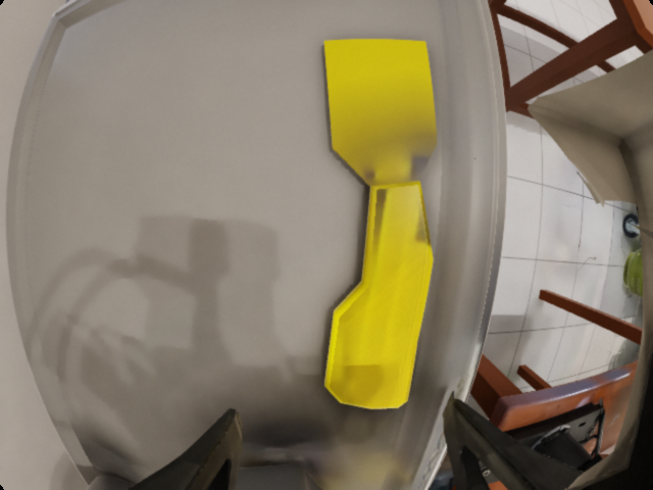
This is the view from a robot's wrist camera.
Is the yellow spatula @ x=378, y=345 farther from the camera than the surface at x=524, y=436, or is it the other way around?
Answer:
I think the surface at x=524, y=436.
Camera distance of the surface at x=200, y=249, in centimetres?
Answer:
It's about 13.8 cm away.
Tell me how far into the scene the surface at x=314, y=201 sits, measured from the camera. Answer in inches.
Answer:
About 5.3 in.
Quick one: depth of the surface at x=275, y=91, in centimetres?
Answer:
12.9 cm from the camera.
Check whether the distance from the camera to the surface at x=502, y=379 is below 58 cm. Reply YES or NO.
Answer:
YES
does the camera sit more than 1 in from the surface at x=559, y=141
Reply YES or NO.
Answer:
NO
